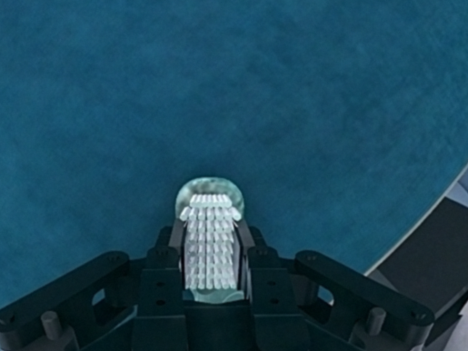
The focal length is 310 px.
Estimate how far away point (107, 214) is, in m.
0.184
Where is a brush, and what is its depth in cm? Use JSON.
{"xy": [209, 211], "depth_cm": 14.4}
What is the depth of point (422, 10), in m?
0.153
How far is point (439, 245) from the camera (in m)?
0.270
